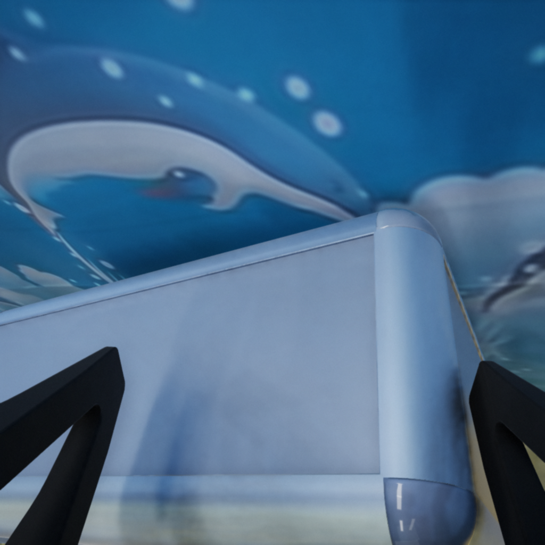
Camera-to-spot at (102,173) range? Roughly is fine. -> 0.20 m.
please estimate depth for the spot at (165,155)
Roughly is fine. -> 0.18 m.
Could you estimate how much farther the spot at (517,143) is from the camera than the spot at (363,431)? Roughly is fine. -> 0.03 m.
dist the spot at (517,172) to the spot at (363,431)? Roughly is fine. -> 0.09 m.
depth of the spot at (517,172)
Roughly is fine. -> 0.14 m.
